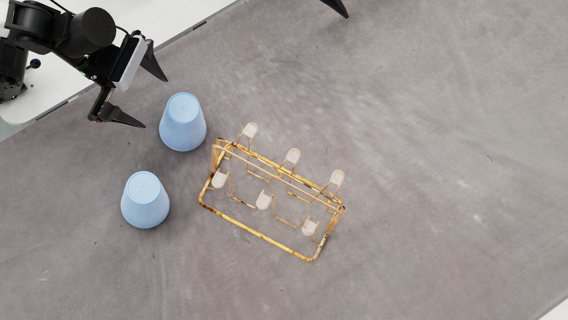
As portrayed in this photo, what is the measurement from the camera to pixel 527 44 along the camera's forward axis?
6.218 ft

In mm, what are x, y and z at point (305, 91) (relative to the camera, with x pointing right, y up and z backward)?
(39, 125, -1819)

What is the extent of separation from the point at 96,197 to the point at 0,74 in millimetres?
262

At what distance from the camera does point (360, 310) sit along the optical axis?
170.7 centimetres

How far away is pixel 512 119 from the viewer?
184.5 centimetres

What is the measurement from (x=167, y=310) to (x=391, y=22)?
0.678m

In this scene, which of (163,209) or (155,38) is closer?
(163,209)

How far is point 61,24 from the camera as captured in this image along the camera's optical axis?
149.9cm

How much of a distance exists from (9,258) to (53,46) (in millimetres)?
386

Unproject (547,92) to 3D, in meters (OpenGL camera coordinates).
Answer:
(0.492, 0.125, -1.869)

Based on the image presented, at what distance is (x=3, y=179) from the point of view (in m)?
1.711

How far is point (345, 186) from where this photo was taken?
69.73 inches

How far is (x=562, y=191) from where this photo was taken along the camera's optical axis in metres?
1.811

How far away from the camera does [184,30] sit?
1.832m

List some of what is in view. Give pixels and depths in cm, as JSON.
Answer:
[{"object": "gold wire cup rack", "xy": [308, 229], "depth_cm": 159.3}, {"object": "blue cup", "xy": [191, 132], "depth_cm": 169.9}]

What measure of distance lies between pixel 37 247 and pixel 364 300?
0.562m

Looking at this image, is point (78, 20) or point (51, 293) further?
point (51, 293)

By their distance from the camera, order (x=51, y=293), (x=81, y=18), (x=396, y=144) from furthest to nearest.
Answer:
(x=396, y=144), (x=51, y=293), (x=81, y=18)
